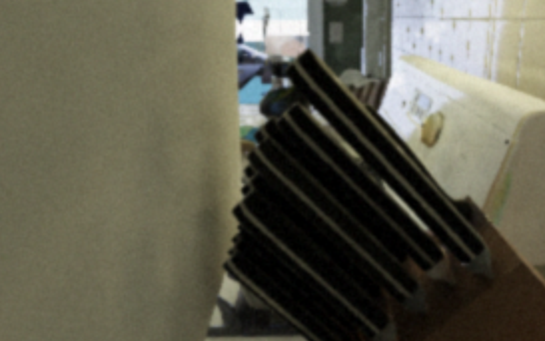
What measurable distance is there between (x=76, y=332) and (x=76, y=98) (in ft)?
0.18

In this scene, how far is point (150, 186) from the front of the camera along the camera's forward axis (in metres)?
0.18

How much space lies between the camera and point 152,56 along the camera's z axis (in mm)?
182

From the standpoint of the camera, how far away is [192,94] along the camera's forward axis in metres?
0.24

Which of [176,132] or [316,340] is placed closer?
[176,132]

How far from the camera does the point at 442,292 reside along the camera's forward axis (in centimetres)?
27.4

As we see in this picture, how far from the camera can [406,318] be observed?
0.931 ft

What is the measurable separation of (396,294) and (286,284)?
6.1 centimetres

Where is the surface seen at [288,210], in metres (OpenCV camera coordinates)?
(0.010, 0.023, 0.282)

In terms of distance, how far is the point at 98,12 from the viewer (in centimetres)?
13.8

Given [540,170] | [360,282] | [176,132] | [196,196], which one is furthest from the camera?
[540,170]

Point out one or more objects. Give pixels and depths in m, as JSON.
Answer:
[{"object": "kitchen knife", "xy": [428, 196], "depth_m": 0.240}]

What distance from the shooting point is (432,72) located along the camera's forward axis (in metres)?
0.82

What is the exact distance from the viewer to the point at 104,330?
142 mm

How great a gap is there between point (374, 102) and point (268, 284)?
144.5 cm

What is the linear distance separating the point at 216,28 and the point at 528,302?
23.1 cm

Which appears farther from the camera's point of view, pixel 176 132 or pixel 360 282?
pixel 360 282

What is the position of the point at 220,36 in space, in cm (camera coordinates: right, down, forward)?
(-3.0, -8.1, 30.9)
